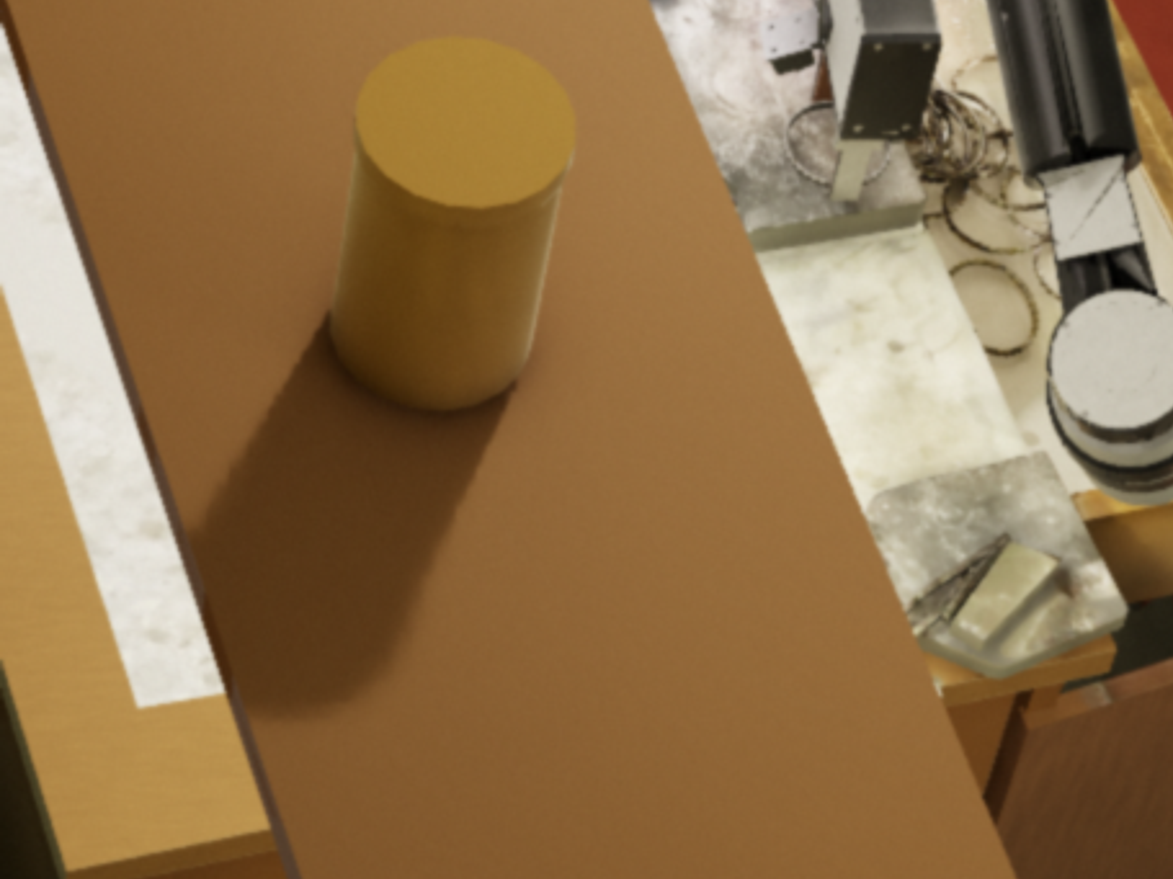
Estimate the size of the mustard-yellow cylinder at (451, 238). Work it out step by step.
Real size ~ 15.2 cm
Opposite edges: (431, 409), (475, 38)
Apparent size = sqrt((475 - 431)**2 + (409 - 38)**2) = 374 px
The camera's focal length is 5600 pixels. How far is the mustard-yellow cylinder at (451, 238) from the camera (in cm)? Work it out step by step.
Distance from the camera = focal length * real size / apparent size = 5600 * 15.2 / 374 = 227.6 cm
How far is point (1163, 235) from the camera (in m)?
3.312
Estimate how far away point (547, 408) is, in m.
2.203
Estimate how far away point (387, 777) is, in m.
2.084
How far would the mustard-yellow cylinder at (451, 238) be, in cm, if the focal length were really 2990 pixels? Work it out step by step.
Distance from the camera = focal length * real size / apparent size = 2990 * 15.2 / 374 = 121.5 cm
